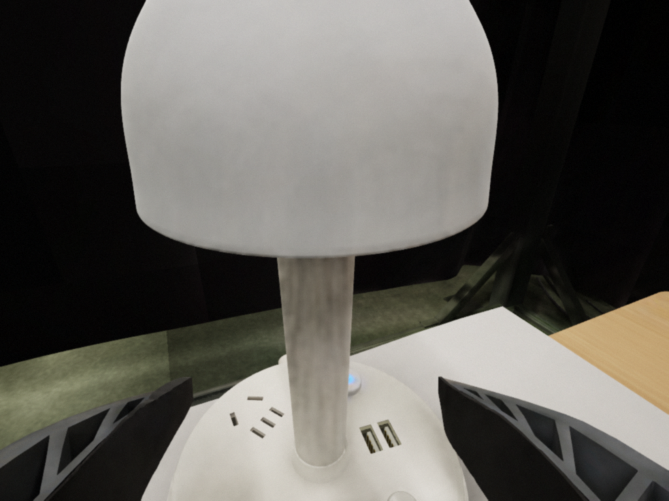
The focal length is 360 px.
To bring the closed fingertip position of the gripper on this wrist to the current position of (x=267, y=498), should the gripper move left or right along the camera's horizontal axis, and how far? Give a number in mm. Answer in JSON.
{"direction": "left", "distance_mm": 18}

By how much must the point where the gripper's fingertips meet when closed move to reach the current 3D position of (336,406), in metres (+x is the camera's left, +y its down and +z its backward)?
(-0.007, 0.002, -0.008)

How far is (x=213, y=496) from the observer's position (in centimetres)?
13.2

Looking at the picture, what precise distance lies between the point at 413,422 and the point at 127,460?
118mm

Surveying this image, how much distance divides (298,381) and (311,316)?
0.03m

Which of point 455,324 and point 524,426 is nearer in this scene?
point 524,426

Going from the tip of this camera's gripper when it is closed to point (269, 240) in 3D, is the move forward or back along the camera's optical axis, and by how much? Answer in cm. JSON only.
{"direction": "back", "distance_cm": 5.7}

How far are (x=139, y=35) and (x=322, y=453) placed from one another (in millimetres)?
134

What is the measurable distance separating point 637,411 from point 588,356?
3.06 inches

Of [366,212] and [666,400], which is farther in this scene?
[666,400]

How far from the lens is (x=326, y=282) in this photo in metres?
0.10

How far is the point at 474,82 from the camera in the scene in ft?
0.20

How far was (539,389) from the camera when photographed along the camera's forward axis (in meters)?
0.22

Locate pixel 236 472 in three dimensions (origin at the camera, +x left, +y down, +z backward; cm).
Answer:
(3.8, 8.6, -14.0)

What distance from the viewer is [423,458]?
0.15 meters

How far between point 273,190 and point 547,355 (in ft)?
0.85

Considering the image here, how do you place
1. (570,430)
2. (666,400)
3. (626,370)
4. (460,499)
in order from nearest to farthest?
(570,430), (460,499), (666,400), (626,370)

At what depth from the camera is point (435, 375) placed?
0.23 meters

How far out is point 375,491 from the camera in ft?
0.44

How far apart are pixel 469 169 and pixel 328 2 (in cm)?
3.6

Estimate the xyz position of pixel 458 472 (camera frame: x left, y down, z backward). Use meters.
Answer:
(-0.049, 0.087, -0.142)

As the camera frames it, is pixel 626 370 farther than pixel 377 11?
Yes

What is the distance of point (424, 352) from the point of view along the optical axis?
247 mm

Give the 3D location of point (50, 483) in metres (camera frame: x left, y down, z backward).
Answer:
(0.049, 0.041, -0.063)

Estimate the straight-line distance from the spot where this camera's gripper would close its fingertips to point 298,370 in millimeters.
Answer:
14

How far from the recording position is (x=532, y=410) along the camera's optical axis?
0.09 meters

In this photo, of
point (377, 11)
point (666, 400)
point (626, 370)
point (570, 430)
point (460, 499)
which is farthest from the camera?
point (626, 370)
